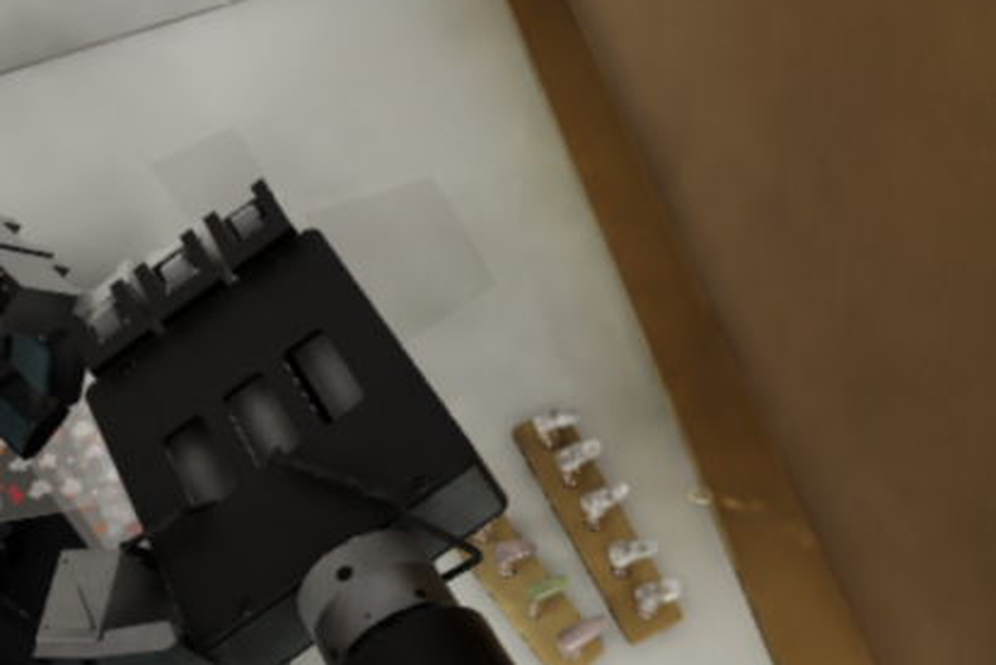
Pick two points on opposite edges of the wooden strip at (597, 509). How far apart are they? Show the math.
True span ≈ 11.0 cm
Edges: (541, 409), (664, 629)
Span in the image = √((664 − 541)² + (629 − 409)²) = 252 px
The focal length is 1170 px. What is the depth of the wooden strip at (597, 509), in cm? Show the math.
Distance = focal length × true span ÷ span in the image = 1170 × 11.0 ÷ 252 = 51.1 cm
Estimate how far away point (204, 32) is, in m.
0.651
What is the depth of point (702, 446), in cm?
52.5
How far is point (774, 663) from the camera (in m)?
0.495
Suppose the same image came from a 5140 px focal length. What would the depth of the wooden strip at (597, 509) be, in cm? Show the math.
Distance = focal length × true span ÷ span in the image = 5140 × 11.0 ÷ 252 = 224.4 cm
